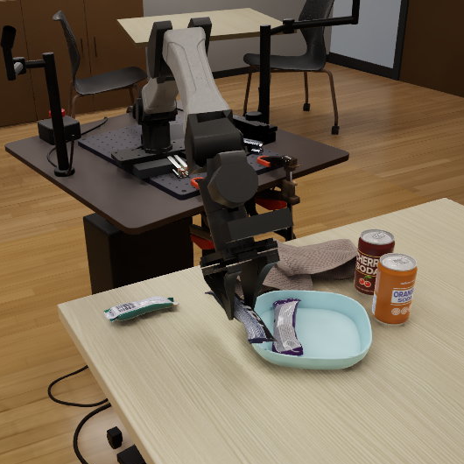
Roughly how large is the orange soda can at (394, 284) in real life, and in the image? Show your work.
Real span ≈ 11.6 cm
Edges: (389, 325), (399, 253)
Span in pixels = √((399 − 389)² + (325 − 253)²) = 73 px
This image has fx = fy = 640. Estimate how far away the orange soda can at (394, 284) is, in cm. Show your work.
Distance from the camera = focal length × real span ÷ span in pixels = 640 × 11.6 ÷ 73 = 101.7 cm
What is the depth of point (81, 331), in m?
1.06
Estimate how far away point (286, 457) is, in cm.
79.3
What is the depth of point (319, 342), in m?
0.98
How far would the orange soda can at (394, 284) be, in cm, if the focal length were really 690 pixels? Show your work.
Distance from the camera = focal length × real span ÷ span in pixels = 690 × 11.6 ÷ 73 = 109.6 cm
